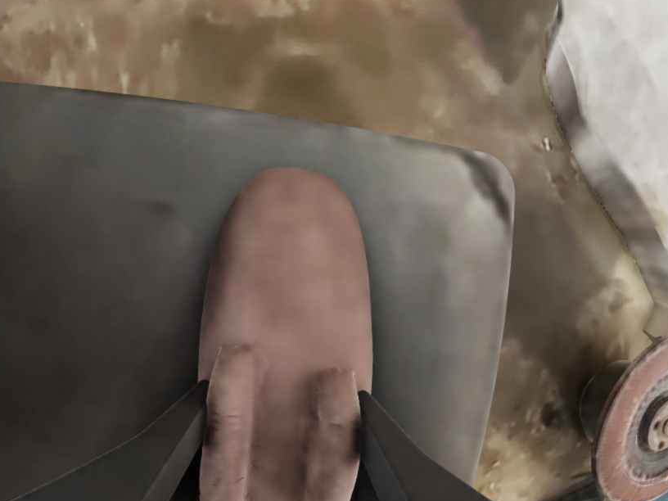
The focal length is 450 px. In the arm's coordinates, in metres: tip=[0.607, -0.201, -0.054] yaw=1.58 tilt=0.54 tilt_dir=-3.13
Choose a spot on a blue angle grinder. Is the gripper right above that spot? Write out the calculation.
Blue angle grinder: at (659, 435)
Where the gripper would land: (282, 402)
Offset right in the image: about 0.217 m
Offset up in the image: about -0.054 m
Image right, in the arm's axes = (cos(yaw), sin(yaw)) = (cos(1.58), sin(1.58)) = (-0.009, 1.000)
Image up, in the arm's axes = (-sin(yaw), cos(yaw)) = (-1.000, -0.009)
Move = offset right * image right + offset up * image up = 0.217 * (-0.009, 1.000) + (-0.054) * (-1.000, -0.009) = (0.052, 0.217) m
New position = tip + move = (0.607, -0.201) + (0.052, 0.217) = (0.659, 0.016) m
Length of the move = sqrt(0.052^2 + 0.217^2) = 0.223 m
Lined up (within 0.02 m)? 0.223 >= 0.02, so no
